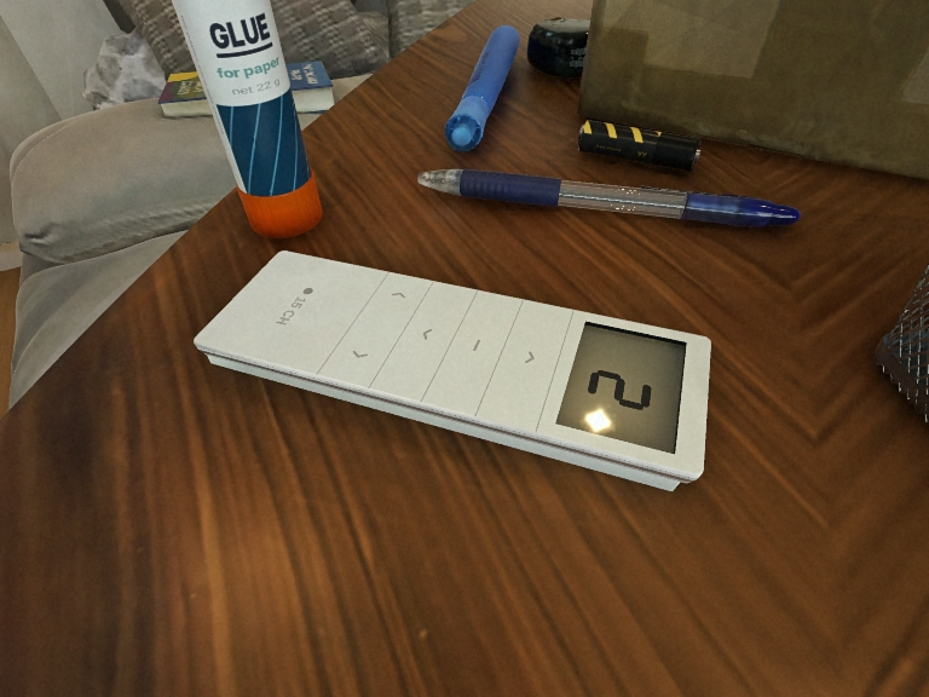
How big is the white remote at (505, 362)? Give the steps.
Real size: about 12.8 cm
Edges: (237, 295), (706, 412)
Size in pixels = sqrt((706 - 237)^2 + (412 - 295)^2) = 483 px
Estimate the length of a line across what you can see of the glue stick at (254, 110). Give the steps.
Real size: about 2.6 cm
Edges: (215, 124), (292, 97)
Size in pixels = sqrt((292 - 215)^2 + (124 - 97)^2) = 82 px
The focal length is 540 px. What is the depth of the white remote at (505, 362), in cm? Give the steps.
Depth = focal length * real size / size in pixels = 540 * 12.8 / 483 = 14.3 cm
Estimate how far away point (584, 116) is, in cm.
26.8
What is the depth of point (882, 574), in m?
0.115
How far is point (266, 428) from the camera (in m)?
0.143
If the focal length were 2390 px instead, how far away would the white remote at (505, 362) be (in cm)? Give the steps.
Depth = focal length * real size / size in pixels = 2390 * 12.8 / 483 = 63.3 cm
